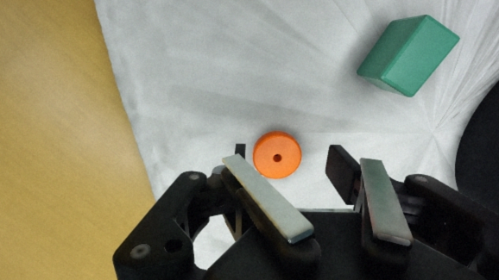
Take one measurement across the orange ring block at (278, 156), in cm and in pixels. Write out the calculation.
Actual size ≈ 3.7 cm
Edges: (259, 137), (293, 172)
Apparent size = √((293 - 259)² + (172 - 137)²) = 49 px
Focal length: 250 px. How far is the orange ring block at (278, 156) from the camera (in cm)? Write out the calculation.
Distance from the camera = focal length · actual size / apparent size = 250 · 3.7 / 49 = 18.9 cm
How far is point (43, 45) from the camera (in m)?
0.165
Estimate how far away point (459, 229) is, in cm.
9.8
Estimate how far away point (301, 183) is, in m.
0.201
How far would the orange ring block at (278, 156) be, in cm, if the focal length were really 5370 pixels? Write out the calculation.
Distance from the camera = focal length · actual size / apparent size = 5370 · 3.7 / 49 = 405.5 cm
